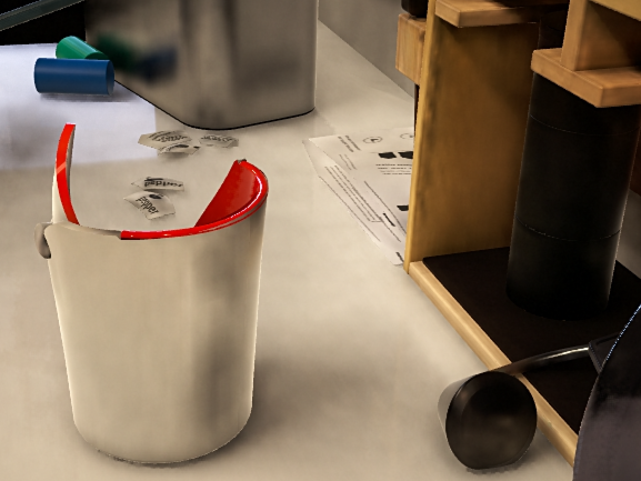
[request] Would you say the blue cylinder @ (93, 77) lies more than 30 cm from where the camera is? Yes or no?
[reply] yes
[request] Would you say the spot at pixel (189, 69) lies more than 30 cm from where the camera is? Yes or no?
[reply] yes
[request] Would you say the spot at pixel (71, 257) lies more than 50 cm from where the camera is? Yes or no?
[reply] no
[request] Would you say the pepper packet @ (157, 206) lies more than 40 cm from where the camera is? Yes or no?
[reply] yes
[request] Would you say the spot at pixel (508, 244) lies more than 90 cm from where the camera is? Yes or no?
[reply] no
